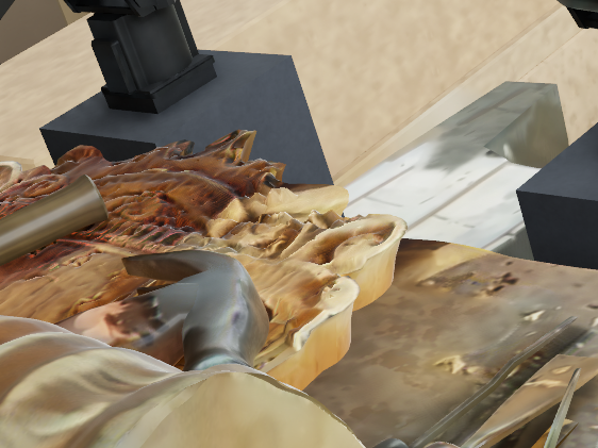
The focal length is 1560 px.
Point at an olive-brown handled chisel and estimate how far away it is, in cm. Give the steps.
Pixel: (15, 228)
Edges: (38, 201), (55, 240)
Span in the image = √((55 - 38)² + (240 - 201)²) = 43 px
Physical span ≈ 2.2 cm
Distance from the camera = focal length × physical span / span in the image = 1560 × 2.2 / 43 = 79.8 cm
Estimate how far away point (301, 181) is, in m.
1.182
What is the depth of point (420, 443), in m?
0.651
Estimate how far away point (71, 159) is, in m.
0.919
